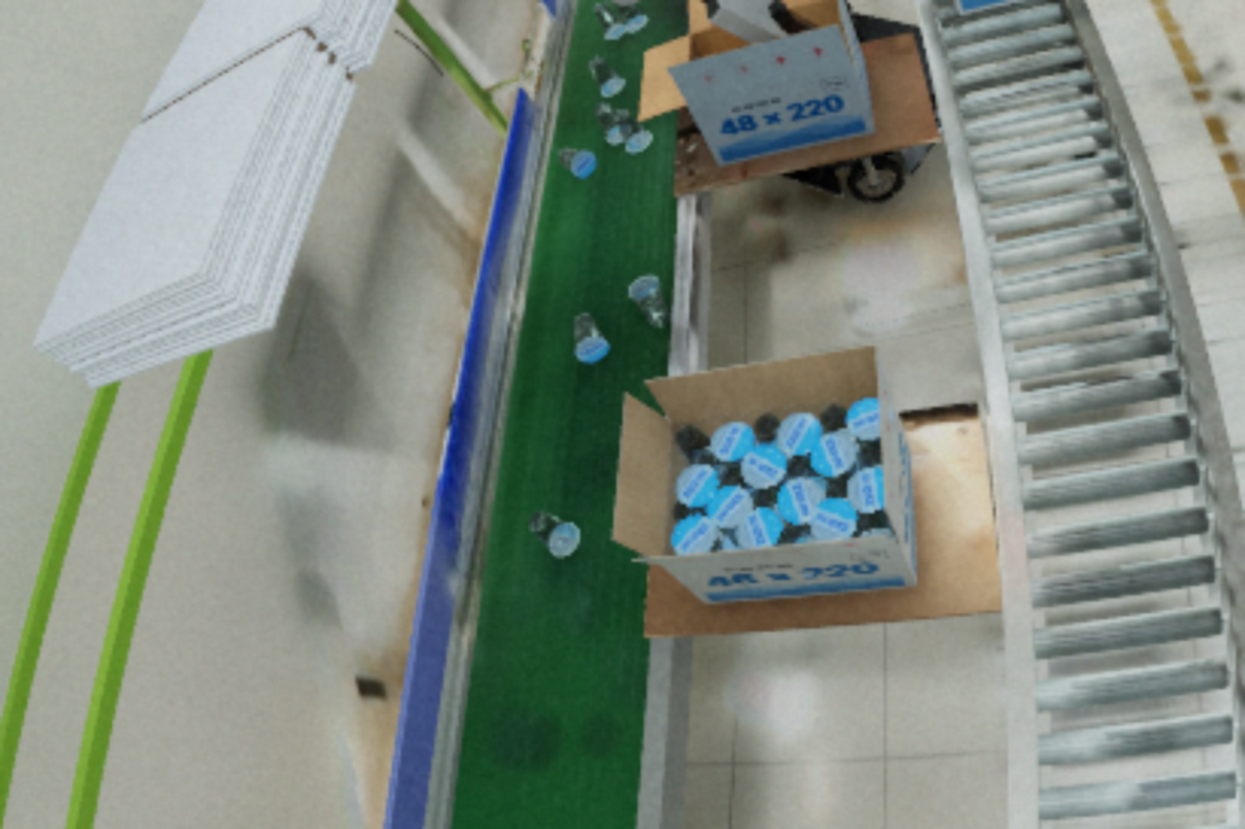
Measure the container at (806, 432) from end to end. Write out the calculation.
Real size ≈ 40.2 cm
Opposite edges: (616, 490), (910, 463)
Size in the image = √((910 - 616)² + (490 - 463)²) = 295 px
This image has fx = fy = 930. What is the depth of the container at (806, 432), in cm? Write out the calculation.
Depth = focal length × real size / size in the image = 930 × 40.2 / 295 = 126.7 cm
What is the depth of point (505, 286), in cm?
191.8
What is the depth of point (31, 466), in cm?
143.3
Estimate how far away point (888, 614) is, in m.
1.220
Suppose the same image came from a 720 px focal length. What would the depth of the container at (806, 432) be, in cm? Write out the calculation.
Depth = focal length × real size / size in the image = 720 × 40.2 / 295 = 98.1 cm
